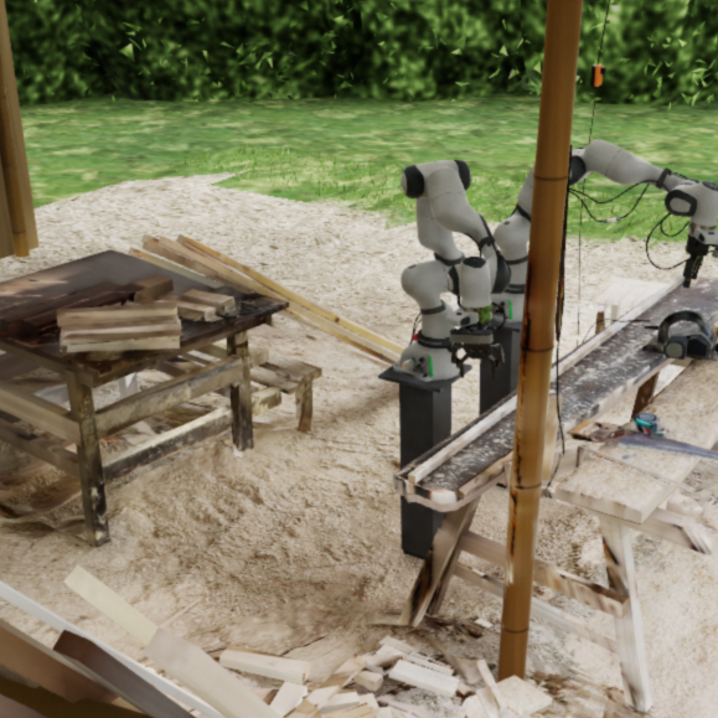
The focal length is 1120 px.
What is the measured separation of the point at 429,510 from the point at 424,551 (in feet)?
0.57

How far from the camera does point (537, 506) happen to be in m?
3.05

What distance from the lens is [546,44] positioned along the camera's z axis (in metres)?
2.61

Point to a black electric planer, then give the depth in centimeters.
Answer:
(692, 346), 379.5 centimeters

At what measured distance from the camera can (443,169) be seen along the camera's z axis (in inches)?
132.12

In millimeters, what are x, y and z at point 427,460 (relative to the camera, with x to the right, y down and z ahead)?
(193, 287, 3167)

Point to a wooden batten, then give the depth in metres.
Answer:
[489,470], 3.114 metres

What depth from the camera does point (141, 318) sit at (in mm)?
3764

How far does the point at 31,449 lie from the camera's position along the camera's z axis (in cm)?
420.2

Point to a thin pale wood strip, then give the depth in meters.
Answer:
(484, 423), 3.377 meters

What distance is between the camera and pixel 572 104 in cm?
265.2

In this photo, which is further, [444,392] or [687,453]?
[444,392]

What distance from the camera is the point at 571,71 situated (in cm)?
261.3

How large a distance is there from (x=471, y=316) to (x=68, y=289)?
190.1 cm

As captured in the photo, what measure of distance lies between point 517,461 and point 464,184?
94.5 centimetres

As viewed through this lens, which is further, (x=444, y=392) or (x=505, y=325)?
(x=505, y=325)

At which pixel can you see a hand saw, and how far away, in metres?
[620,432], 3.311 metres

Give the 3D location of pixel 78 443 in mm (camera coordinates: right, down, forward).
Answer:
(-960, 289, 3854)

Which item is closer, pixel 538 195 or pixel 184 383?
pixel 538 195

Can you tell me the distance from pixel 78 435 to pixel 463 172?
5.164ft

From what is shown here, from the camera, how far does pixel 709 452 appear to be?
10.478 ft
